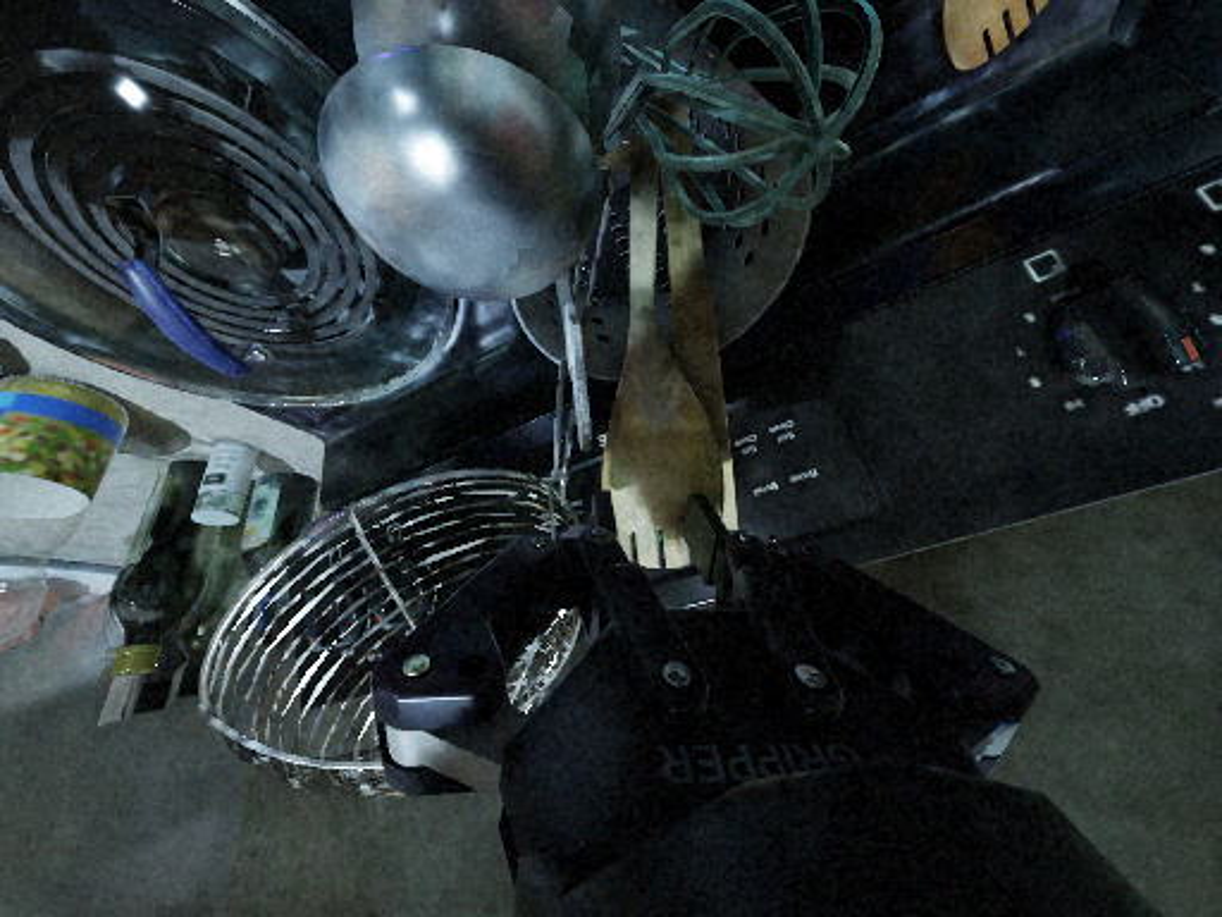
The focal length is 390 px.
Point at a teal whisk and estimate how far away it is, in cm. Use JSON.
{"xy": [812, 134], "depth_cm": 7.2}
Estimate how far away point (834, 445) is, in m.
0.23
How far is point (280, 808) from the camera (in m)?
0.44
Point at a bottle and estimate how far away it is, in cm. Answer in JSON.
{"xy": [142, 610], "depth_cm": 43.1}
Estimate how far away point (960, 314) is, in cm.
22.0
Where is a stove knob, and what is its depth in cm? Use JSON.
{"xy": [1096, 328], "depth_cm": 19.1}
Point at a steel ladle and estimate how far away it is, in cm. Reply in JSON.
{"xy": [426, 182], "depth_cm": 7.6}
